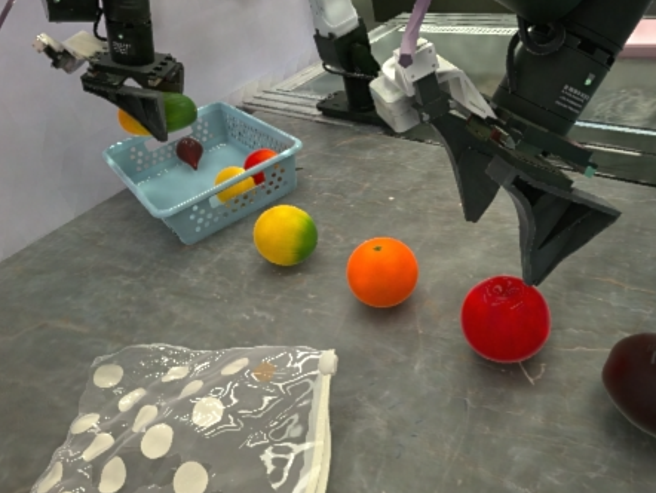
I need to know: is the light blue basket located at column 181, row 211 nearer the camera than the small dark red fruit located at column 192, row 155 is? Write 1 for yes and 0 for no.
1
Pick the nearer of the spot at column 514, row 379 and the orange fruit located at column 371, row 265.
the spot at column 514, row 379
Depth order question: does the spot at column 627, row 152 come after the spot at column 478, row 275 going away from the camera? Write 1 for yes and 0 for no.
1
